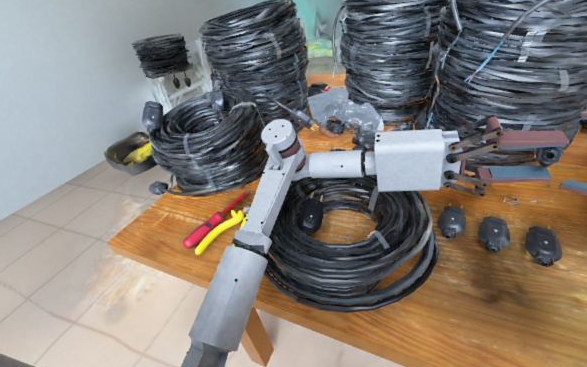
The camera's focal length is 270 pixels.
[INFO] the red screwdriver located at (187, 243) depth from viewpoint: 528 millimetres
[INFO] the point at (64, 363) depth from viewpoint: 1189 millimetres
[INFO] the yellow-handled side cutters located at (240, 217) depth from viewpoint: 577 millimetres
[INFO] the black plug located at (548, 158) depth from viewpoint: 296 millimetres
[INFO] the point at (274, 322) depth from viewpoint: 1186 millimetres
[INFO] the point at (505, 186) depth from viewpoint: 550 millimetres
